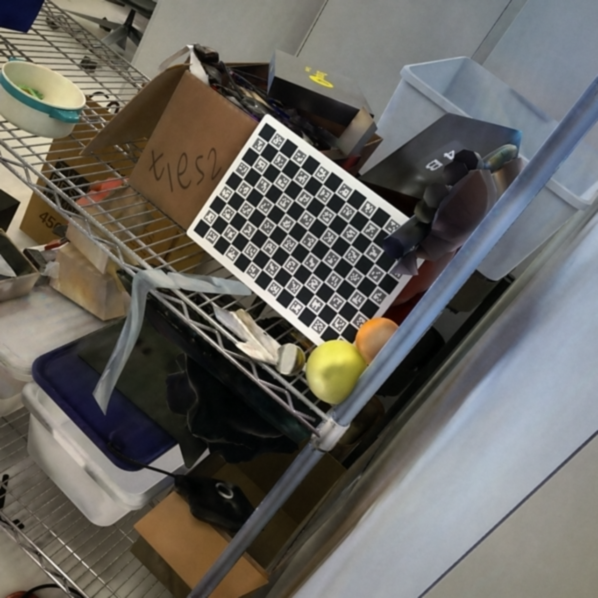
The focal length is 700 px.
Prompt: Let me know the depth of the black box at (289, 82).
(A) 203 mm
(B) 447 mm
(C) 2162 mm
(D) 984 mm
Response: (D)

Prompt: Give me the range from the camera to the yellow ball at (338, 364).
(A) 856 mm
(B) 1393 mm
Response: (A)

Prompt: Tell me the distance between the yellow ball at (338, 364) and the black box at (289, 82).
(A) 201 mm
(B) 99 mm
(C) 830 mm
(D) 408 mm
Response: (D)

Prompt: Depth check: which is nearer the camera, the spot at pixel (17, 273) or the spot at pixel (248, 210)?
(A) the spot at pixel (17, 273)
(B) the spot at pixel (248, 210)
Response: (B)

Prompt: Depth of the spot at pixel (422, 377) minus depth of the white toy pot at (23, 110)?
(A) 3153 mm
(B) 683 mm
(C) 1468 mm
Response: (B)

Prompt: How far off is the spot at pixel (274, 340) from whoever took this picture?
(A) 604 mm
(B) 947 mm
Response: (B)

